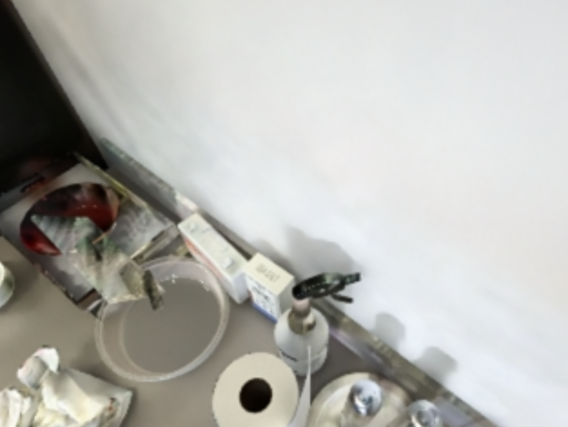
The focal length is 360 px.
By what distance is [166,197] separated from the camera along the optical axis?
3.147 ft

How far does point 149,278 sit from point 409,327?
1.778 feet

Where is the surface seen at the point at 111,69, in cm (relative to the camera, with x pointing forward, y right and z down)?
(72.1, -31.6, -26.1)

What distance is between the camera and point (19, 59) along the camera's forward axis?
914mm

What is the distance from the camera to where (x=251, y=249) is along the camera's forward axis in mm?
798

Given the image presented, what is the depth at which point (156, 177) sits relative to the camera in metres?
0.958

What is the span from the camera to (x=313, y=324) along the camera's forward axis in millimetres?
595

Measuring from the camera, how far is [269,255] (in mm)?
769

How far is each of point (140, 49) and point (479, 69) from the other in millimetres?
510

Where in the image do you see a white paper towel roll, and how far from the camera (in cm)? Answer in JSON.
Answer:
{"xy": [258, 402], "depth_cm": 54.7}

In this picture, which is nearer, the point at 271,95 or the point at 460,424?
the point at 271,95

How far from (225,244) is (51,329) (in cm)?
43.3

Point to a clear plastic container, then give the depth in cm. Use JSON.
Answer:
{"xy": [167, 344], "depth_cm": 76.0}

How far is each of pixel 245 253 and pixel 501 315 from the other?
1.764 ft

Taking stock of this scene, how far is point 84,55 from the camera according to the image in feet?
2.527

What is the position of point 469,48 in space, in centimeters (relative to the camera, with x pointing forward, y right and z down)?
(25.0, 12.9, -11.3)

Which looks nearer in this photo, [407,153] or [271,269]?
[407,153]

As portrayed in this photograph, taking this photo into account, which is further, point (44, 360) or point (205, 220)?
point (205, 220)

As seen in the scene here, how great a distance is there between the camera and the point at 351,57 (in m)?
0.324
